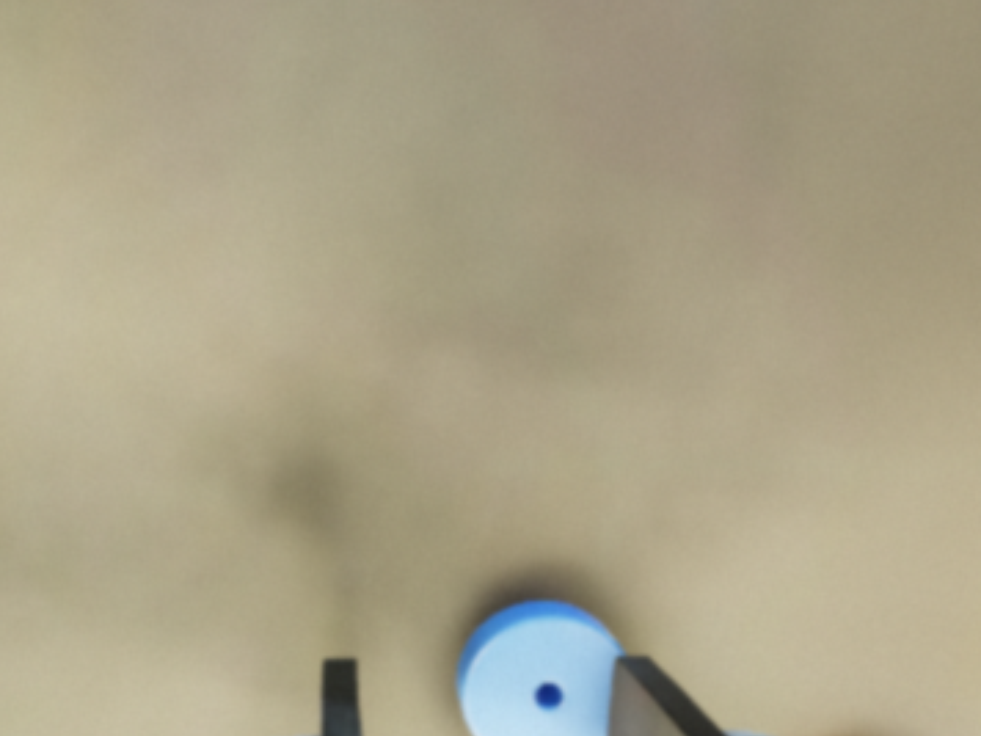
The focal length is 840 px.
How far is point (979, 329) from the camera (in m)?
0.17
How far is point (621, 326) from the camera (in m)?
0.17
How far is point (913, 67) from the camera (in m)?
0.16
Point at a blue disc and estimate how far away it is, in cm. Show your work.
Location: (577, 679)
Edge pixels: (457, 668), (608, 699)
Apparent size = sqrt((608 - 457)^2 + (699 - 668)^2) = 154 px
Real size: about 3.1 cm
Depth = focal length * real size / apparent size = 840 * 3.1 / 154 = 16.9 cm
